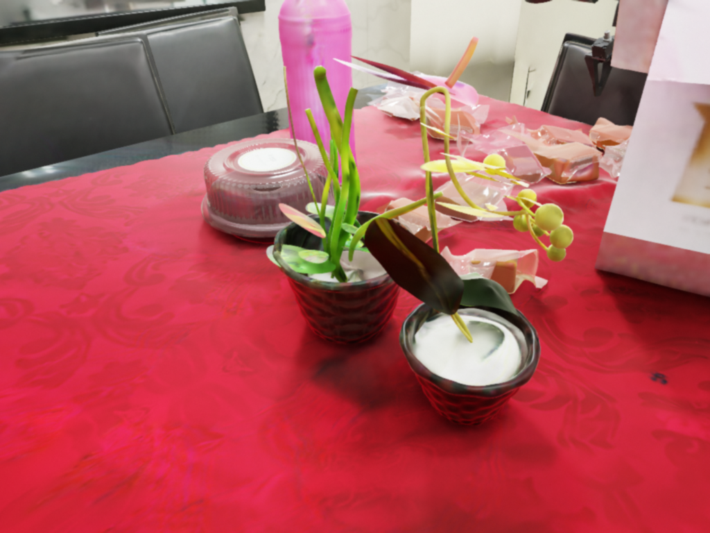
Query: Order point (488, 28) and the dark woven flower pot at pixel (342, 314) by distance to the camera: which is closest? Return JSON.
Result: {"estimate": "dark woven flower pot at pixel (342, 314)"}
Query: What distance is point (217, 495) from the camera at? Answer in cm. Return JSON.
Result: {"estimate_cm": 40.1}
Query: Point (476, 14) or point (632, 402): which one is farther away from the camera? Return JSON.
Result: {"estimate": "point (476, 14)"}
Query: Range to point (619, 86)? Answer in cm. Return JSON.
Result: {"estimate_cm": 112.6}
